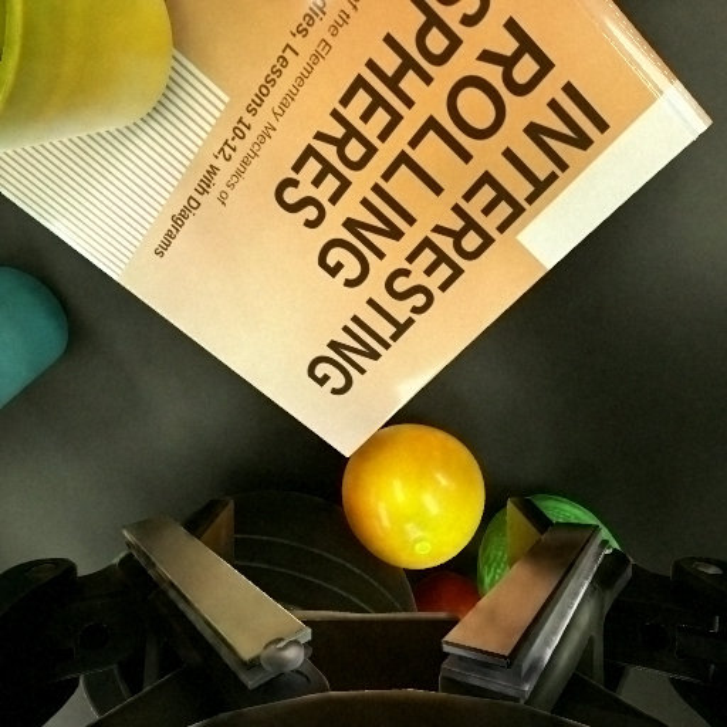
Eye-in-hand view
Depth-wise, of the surface at (430, 673) and the yellow ball at (415, 496), the nearer is the surface at (430, 673).
In the comparison between the surface at (90, 203) and the surface at (399, 422), the closer to the camera is the surface at (90, 203).
The black bowl at (327, 520) lies at roughly 23.8 centimetres from the camera.
